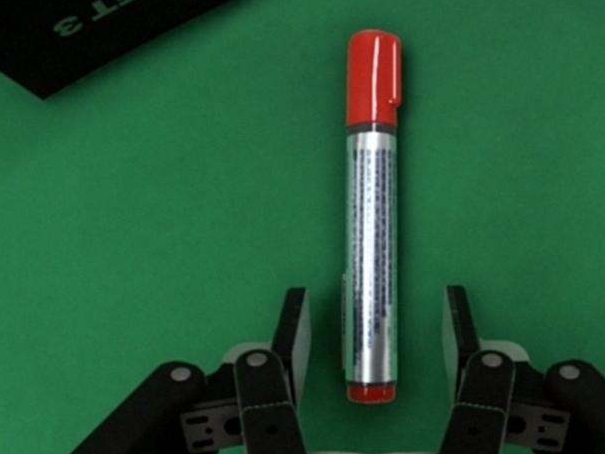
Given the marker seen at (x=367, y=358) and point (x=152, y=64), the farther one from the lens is point (x=152, y=64).
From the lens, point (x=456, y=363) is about 15.2 centimetres away.
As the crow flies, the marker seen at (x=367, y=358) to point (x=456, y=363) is 4.6 centimetres.
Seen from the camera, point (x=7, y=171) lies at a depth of 23.4 centimetres.
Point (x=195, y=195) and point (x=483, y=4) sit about 13.3 centimetres from each other.
